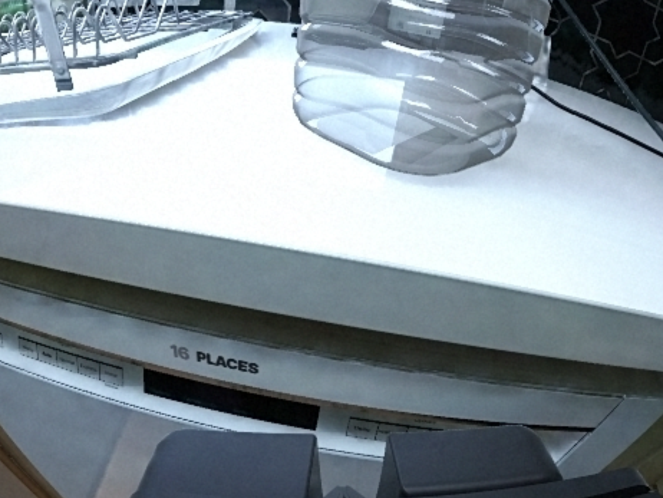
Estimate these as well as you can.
Question: How far is the dish drying rack seen at x=42, y=5 from me, looking through this camera? [cm] Roughly is fine.
Answer: 21

Question: Now determine: the spot at x=88, y=461 or the spot at x=3, y=302, which is farther from the camera?
Answer: spot at x=88, y=461

Question: What's the distance from my viewpoint to the spot at x=623, y=448? [cm] Roughly is fine.
Answer: 25

Question: does the spot at x=438, y=477 sit further than 2 cm away from the lens
Answer: yes

Question: Could you estimate how far the spot at x=228, y=10 is from the camera? [cm] Roughly is fine.
Answer: 51

